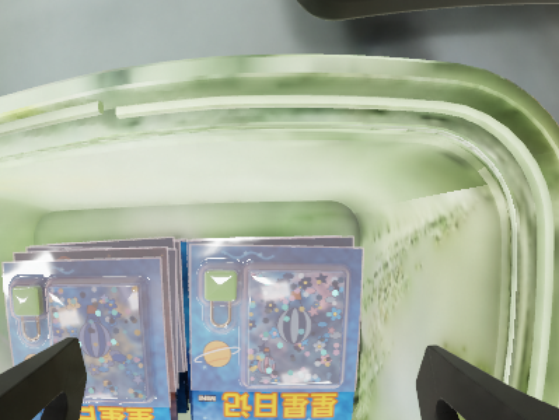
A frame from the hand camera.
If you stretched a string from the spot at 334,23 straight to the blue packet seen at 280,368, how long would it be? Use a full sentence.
distance from the spot at 334,23 to the blue packet seen at 280,368 is roughly 24.4 cm
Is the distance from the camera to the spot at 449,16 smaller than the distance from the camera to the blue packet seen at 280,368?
no
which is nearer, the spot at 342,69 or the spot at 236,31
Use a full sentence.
Between the spot at 342,69 and the spot at 236,31, the one closer to the camera is the spot at 342,69.
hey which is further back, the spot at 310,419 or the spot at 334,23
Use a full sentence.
Given the spot at 310,419 and the spot at 334,23, the farther one from the lens is the spot at 334,23.
